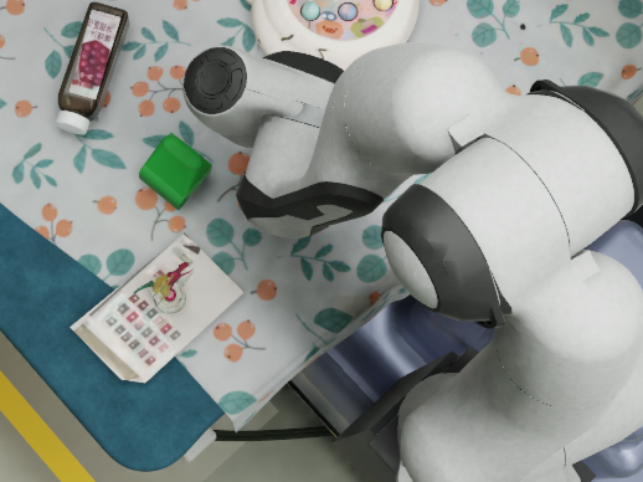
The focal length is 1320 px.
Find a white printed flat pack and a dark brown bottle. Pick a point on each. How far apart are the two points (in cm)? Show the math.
White printed flat pack: pixel (121, 334), depth ≈ 160.9 cm
Dark brown bottle: pixel (104, 30), depth ≈ 166.1 cm
Offset in the image plane ≈ 37.6 cm
Depth offset = 166.1 - 160.9 = 5.2 cm
Total distance = √(offset in the image plane² + depth offset²) = √(37.6² + 5.2²) = 38.0 cm
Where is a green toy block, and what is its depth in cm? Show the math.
Location: (178, 175)
Edges: (152, 153), (196, 188)
Size in the image = √((196 - 152)² + (188 - 153)²) = 56 px
True size ≈ 6.9 cm
Distance = focal length · true size / size in the image = 1320 · 6.9 / 56 = 162.6 cm
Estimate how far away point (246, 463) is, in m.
2.306
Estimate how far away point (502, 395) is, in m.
1.100
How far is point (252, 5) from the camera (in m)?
1.695
